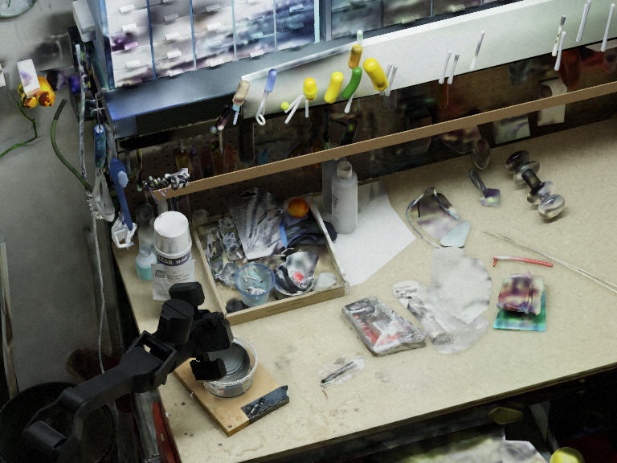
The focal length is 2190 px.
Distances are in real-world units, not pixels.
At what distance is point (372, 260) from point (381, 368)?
10.46 inches

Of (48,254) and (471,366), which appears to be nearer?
(471,366)

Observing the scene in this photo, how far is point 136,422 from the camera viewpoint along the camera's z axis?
482.0 cm

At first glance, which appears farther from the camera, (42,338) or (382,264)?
(42,338)

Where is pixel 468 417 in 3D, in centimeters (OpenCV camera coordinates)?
(30.5, 35.4, 416.7)

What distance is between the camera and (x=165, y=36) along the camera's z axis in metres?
3.798

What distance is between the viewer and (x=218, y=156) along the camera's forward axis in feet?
14.010

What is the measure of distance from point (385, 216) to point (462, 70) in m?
0.536

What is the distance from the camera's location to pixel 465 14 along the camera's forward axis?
3.876m

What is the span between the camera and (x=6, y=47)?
3.990m

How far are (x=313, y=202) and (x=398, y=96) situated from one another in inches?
10.78

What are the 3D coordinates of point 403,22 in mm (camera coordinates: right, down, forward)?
(171, -375, 3930)

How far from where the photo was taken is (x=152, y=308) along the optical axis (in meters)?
4.272

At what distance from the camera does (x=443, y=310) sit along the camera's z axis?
13.937 ft

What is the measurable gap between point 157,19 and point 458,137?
0.882m

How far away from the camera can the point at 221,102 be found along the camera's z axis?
12.657ft

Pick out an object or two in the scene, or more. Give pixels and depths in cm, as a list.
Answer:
- dish brush (97, 194): 407.4 cm
- clear round plastic container (218, 390): 407.3 cm
- flat package (379, 331): 419.5 cm
